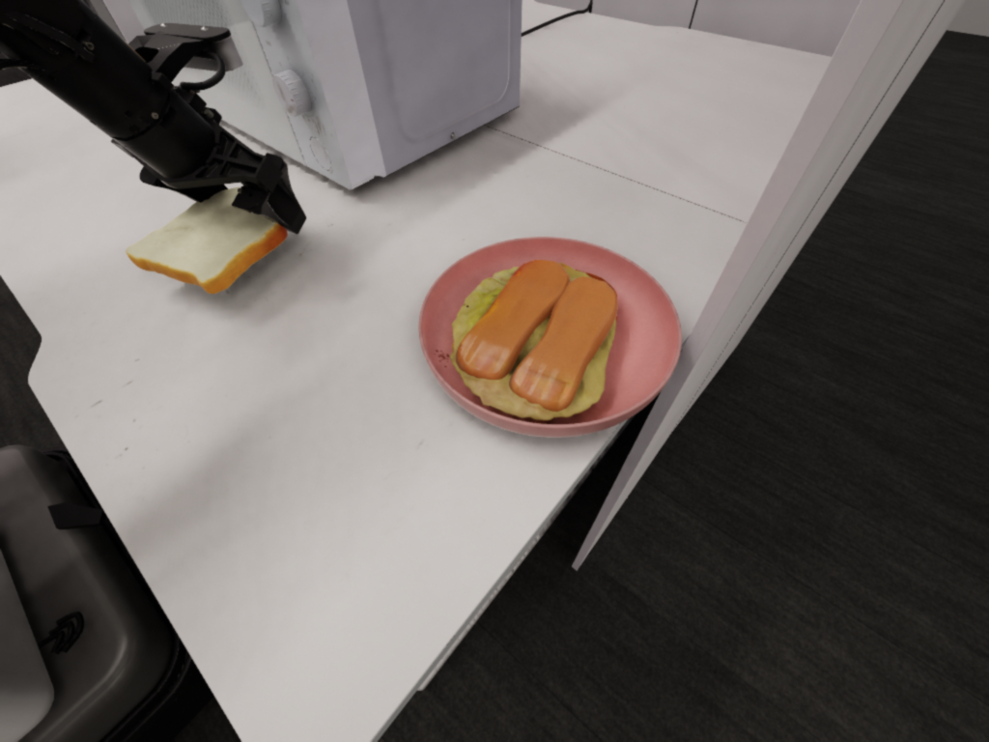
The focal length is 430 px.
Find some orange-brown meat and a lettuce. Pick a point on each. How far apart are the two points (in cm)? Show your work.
Orange-brown meat: pixel (560, 381), depth ≈ 30.6 cm
Lettuce: pixel (592, 375), depth ≈ 31.5 cm
Difference in the image plane ≈ 2.5 cm
Depth difference = 31.5 − 30.6 = 0.9 cm
Distance = √(difference in the image plane² + depth difference²) = √(2.5² + 0.9²) = 2.7 cm
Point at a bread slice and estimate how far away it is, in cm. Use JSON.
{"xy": [212, 254], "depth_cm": 37.3}
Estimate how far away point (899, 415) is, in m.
1.172
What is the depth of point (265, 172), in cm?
33.6
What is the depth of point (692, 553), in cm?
96.8
